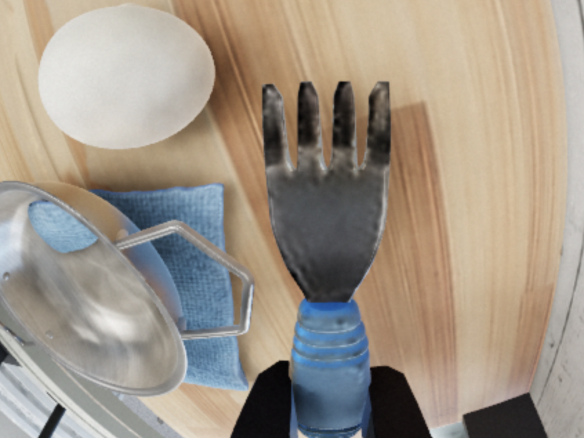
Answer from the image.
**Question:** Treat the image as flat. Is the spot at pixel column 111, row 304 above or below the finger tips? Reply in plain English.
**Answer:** The spot at pixel column 111, row 304 appears above the finger tips in the image.

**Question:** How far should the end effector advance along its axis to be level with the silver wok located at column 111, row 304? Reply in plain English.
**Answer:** Along the tool axis, the silver wok located at column 111, row 304 sits beyond the tool tip by 2.8cm.

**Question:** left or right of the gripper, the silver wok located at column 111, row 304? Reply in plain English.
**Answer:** The silver wok located at column 111, row 304 lies to the gripper's left.

